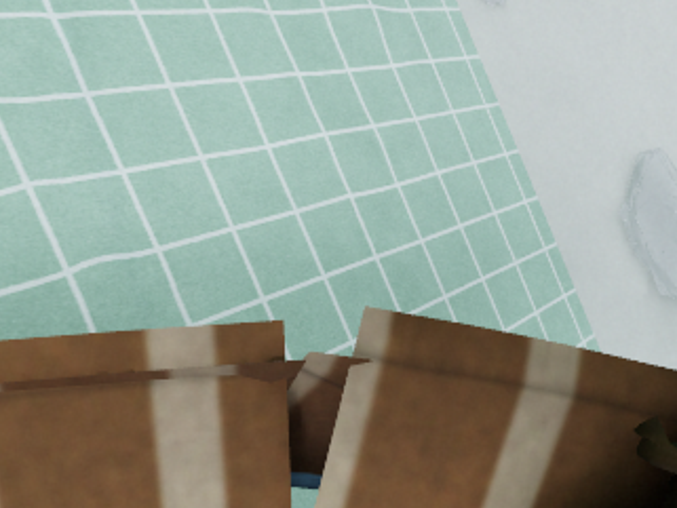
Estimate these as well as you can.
Question: what depth is pixel column 602, row 7 at
I need it in millimetres.
Answer: 843mm

Question: Find the distance between the clear plastic bag at column 671, row 239 and pixel column 306, row 15. I need it in millimetres.
Answer: 406mm

Question: Is the distance from the camera to pixel column 450, row 112 smaller than the distance from the camera to the clear plastic bag at column 671, row 239?
Answer: yes

Question: Pixel column 332, row 34 is how far from the camera, in millimetres?
Answer: 524mm

Question: Need depth of pixel column 306, row 15 from the camera. I need it in millimetres.
Answer: 513mm

Question: Let me check the distance from pixel column 15, row 435 to pixel column 332, row 34. I need it in millimetres.
Answer: 458mm

Question: Need depth of pixel column 15, row 435 from the camera. I need it in millimetres.
Answer: 94mm

